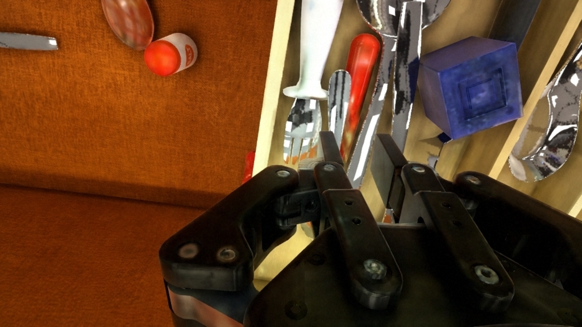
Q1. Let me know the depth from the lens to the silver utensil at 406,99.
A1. 20.2cm

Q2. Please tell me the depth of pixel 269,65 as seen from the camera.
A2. 17.9cm

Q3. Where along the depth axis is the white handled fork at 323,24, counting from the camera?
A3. 18.8cm

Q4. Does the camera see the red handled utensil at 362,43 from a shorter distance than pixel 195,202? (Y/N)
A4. Y

